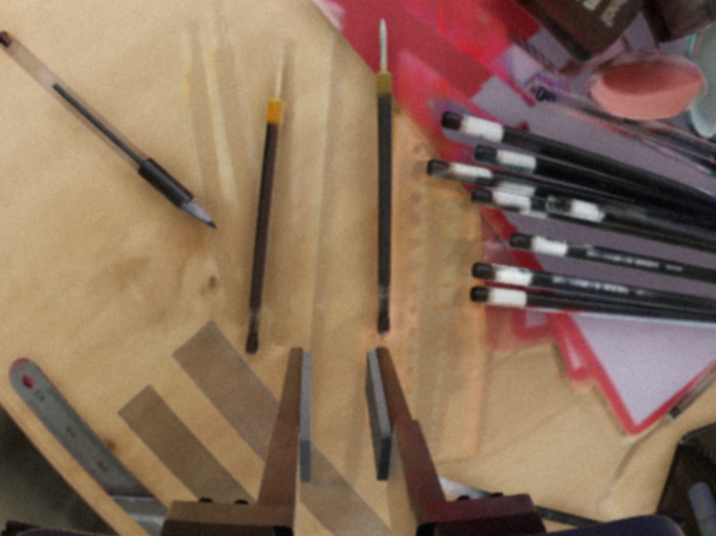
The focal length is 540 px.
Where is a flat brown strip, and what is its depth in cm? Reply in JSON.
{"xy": [219, 480], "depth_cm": 25.1}
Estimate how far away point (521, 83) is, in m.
0.198
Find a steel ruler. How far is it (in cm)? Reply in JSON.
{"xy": [96, 452], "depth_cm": 24.8}
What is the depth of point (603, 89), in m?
0.179
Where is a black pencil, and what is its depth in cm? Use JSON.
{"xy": [567, 173], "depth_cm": 19.7}
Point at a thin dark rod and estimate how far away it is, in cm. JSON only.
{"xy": [274, 106], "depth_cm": 20.1}
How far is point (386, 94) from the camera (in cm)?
19.4
